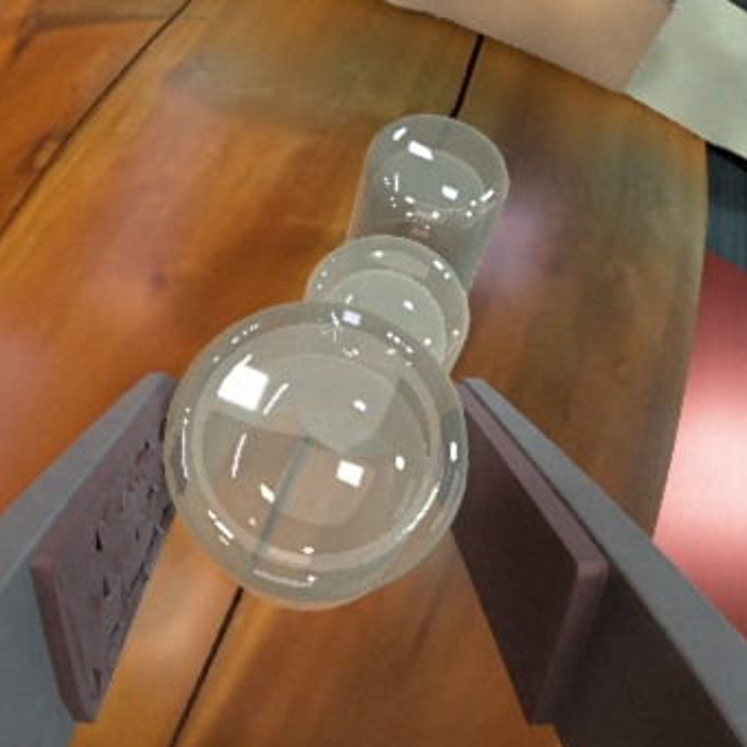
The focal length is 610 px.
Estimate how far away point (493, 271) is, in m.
0.220
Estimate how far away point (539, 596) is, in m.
0.053
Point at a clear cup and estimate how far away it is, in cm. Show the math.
Location: (299, 493)
Endpoints: (209, 343), (423, 557)
Size in the image = sqrt((423 - 209)^2 + (557 - 343)^2) = 303 px
True size ≈ 4.0 cm
Distance = focal length * true size / size in the image = 610 * 4.0 / 303 = 8.1 cm
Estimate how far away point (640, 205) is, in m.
0.232
